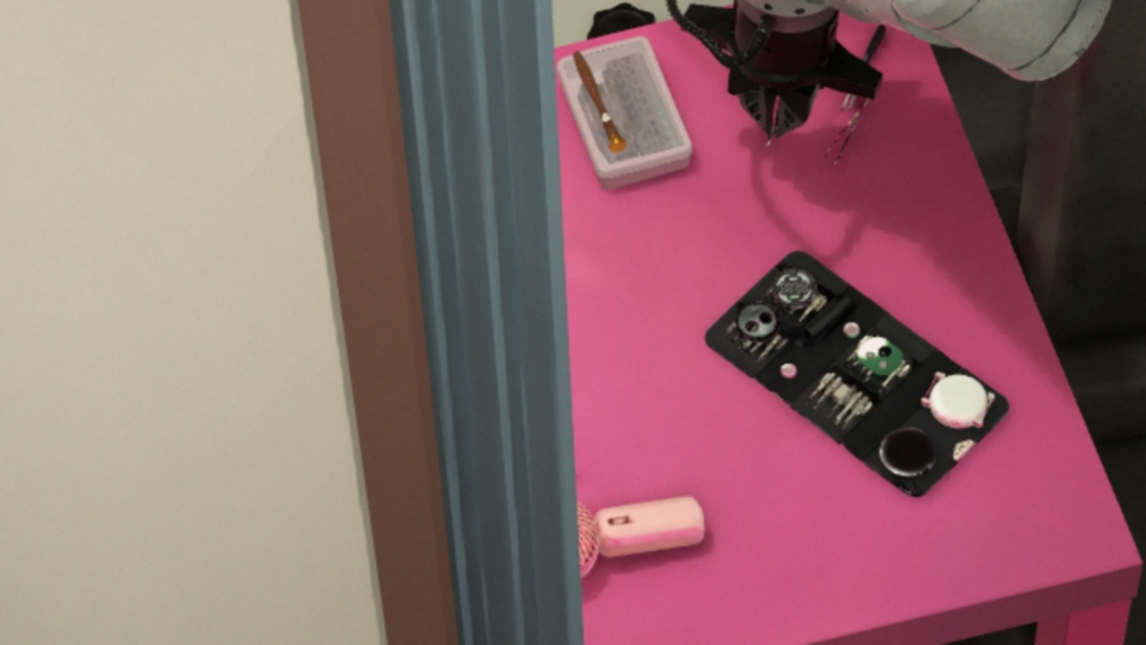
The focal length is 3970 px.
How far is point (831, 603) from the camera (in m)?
2.763
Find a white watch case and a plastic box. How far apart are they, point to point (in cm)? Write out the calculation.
White watch case: pixel (961, 394), depth ≈ 284.3 cm
Plastic box: pixel (642, 88), depth ≈ 298.4 cm
Gap across the image ≈ 31.6 cm
Depth gap = 298.4 - 284.3 = 14.1 cm
Distance = √(gap across the image² + depth gap²) = √(31.6² + 14.1²) = 34.6 cm
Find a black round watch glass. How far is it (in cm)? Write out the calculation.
Location: (916, 448)
Opposite edges: (880, 452), (936, 452)
Apparent span = 936 - 880 = 56 px
True span ≈ 4.0 cm
Depth = focal length × true span / apparent span = 3970 × 4.0 / 56 = 283.6 cm
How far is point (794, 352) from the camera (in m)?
2.879
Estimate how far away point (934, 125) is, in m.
2.993
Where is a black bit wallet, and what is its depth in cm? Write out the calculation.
Location: (827, 385)
Opposite edges: (746, 293), (966, 454)
Apparent span = √((966 - 746)² + (454 - 293)²) = 273 px
True span ≈ 20.6 cm
Depth = focal length × true span / apparent span = 3970 × 20.6 / 273 = 299.6 cm
